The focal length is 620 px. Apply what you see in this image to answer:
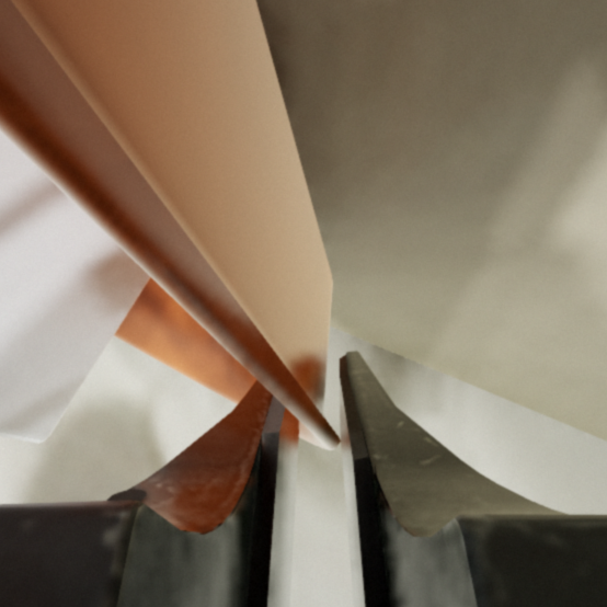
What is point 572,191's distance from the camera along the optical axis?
0.110 metres

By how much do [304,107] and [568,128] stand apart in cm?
4.9

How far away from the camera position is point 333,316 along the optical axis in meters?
0.225

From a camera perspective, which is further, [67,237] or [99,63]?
[67,237]

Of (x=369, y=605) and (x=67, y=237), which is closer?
(x=369, y=605)

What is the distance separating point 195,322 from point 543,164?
11.4 cm

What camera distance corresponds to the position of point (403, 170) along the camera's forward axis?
0.127 metres

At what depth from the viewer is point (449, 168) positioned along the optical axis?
12.0 cm

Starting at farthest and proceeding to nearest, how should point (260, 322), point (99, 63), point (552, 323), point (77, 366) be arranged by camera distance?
point (552, 323), point (77, 366), point (260, 322), point (99, 63)

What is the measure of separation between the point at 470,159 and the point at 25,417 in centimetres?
10.1

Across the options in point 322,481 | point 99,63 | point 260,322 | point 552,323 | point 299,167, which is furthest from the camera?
point 322,481

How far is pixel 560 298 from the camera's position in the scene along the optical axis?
14.5cm

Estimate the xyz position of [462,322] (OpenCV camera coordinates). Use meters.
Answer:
(0.046, 0.006, 0.181)

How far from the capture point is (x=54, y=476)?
221 millimetres

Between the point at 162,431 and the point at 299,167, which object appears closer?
the point at 299,167

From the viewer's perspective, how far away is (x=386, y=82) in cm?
10.6

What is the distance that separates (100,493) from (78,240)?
0.432 feet

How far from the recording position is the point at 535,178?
0.366 feet

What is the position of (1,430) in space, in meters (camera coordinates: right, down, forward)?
(-0.059, 0.025, 0.121)

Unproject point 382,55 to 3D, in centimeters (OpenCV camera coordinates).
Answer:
(1.3, -4.0, 10.1)

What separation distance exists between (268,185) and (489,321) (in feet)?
0.376

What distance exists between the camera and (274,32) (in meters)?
0.107

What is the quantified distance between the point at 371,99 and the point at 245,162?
0.184ft
